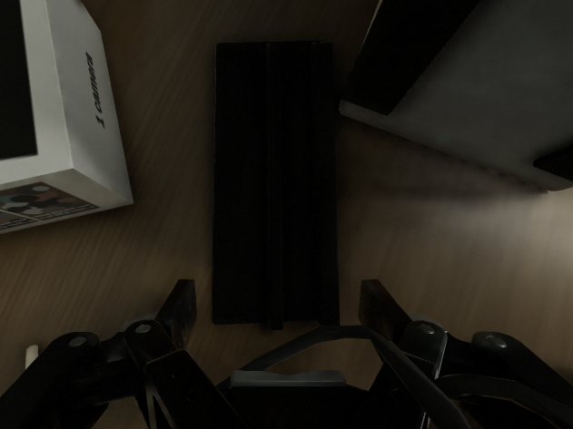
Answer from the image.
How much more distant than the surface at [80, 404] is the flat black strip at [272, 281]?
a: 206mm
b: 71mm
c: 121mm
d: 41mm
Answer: b
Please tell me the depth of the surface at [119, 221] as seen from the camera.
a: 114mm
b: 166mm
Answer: b
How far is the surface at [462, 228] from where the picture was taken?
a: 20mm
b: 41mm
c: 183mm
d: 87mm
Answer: c
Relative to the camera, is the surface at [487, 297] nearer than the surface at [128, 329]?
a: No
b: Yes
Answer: a
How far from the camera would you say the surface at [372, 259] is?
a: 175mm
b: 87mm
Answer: a
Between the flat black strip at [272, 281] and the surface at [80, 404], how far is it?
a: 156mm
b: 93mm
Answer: b
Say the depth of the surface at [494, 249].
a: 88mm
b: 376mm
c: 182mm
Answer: c
